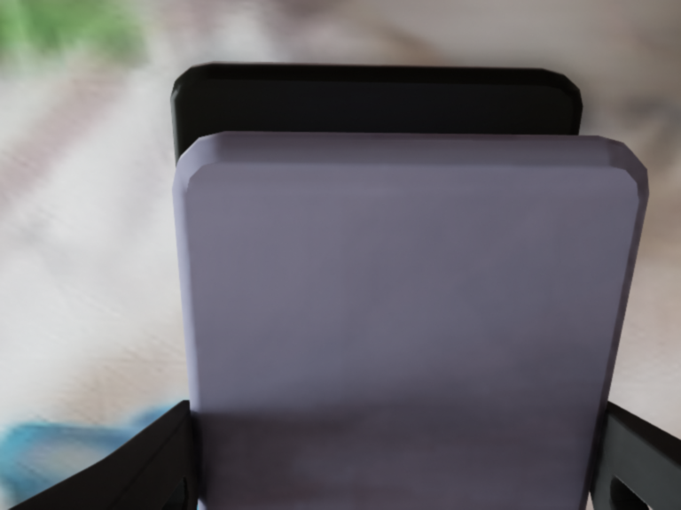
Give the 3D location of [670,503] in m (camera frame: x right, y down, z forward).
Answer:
(0.047, 0.035, 0.116)

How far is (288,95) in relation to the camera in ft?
0.566

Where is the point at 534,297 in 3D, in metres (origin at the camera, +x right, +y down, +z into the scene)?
(0.031, 0.007, 0.128)

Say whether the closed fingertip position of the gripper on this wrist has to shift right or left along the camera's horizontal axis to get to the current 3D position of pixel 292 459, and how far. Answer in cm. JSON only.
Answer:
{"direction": "left", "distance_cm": 1.8}

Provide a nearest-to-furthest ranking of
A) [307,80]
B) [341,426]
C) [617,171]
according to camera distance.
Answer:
[617,171] → [341,426] → [307,80]

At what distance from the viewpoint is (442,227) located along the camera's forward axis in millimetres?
123

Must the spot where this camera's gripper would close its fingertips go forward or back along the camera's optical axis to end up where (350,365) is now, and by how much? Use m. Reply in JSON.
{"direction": "back", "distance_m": 0.018}

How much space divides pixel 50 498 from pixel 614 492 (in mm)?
91

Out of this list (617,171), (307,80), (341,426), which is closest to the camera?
(617,171)

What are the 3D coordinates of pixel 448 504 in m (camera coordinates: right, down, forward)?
(0.020, 0.045, 0.148)

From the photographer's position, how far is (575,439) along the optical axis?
0.464ft

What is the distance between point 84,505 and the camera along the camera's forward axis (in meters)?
0.099

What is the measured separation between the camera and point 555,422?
5.50 inches

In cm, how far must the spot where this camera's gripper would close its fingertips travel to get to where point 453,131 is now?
6.5

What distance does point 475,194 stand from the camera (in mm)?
120

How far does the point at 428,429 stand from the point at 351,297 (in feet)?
0.097

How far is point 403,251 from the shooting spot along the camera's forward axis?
12.5 cm

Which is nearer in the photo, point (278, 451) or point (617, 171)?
point (617, 171)

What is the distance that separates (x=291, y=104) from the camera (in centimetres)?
17.3

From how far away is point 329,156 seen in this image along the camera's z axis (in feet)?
0.388

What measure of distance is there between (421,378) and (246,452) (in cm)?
3.4

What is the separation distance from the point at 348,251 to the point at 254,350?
23 mm

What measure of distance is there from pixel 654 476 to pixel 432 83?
0.294 ft

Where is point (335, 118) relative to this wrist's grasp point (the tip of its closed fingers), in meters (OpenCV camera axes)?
(-0.011, -0.062, 0.023)

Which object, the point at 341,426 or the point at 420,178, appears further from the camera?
the point at 341,426

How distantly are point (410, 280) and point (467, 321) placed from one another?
0.040ft

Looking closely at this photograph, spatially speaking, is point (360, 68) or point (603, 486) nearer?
point (603, 486)
